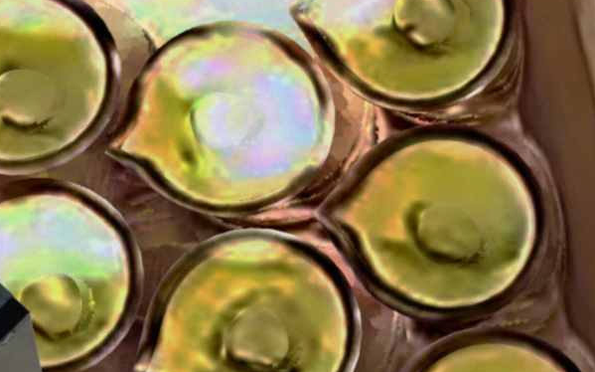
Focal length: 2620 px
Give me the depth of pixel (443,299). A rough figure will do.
Pixel (443,299) is at a depth of 0.86 metres.
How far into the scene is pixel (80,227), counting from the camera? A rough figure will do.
The z-distance from the camera to pixel (80,227) is 0.87 metres.
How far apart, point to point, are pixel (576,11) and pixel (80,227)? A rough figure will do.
A string stretched from pixel (576,11) to pixel (80,227) would measure 0.18 metres.
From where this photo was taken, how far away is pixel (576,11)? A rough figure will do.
The camera depth at pixel (576,11) is 0.85 metres.
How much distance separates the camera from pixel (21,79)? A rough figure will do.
The distance from the camera to pixel (21,79) is 0.87 metres.
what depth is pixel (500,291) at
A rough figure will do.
In this image, the depth of pixel (500,291) is roughly 0.86 metres.
